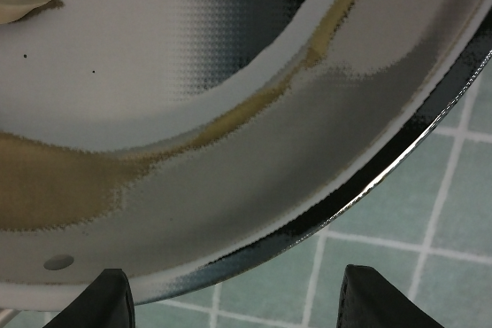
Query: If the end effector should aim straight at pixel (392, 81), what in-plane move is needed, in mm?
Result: That's 43 mm right and 38 mm up.
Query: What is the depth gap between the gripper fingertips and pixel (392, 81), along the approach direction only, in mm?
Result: Pixel (392, 81) is 47 mm ahead.
